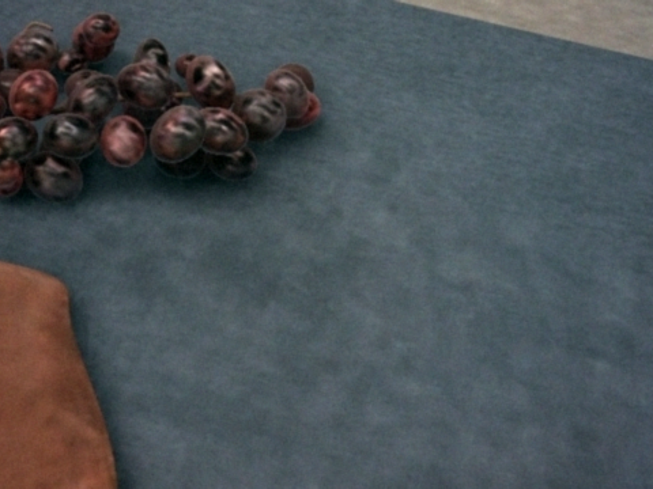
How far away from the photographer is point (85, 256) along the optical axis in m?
0.386

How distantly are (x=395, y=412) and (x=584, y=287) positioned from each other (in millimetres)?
98

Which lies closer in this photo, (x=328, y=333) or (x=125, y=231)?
(x=328, y=333)

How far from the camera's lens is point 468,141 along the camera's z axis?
17.93 inches

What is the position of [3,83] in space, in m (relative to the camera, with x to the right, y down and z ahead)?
(-0.132, -0.066, 0.430)

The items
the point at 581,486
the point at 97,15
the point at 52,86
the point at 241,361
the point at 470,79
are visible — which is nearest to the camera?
the point at 581,486

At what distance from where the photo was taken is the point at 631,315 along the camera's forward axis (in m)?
0.386

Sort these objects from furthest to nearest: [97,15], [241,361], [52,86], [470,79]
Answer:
[470,79] > [97,15] > [52,86] > [241,361]

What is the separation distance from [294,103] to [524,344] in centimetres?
13.4

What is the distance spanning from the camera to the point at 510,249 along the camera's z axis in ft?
1.336

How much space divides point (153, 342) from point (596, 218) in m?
0.186

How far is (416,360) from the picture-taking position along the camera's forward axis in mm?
362

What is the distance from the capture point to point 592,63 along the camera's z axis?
510 mm

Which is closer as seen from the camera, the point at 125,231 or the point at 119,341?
the point at 119,341

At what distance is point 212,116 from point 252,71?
99mm

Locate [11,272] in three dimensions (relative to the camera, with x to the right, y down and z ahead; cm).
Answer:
(-10.8, 1.0, 35.8)

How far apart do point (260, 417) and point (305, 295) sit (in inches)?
2.27

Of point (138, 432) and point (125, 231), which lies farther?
point (125, 231)

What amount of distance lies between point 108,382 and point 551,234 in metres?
0.182

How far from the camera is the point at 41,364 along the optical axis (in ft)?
1.073

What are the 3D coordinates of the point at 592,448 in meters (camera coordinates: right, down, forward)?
(0.086, 0.066, 0.340)

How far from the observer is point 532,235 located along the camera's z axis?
0.414 metres

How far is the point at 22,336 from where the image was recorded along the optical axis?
1.096 feet
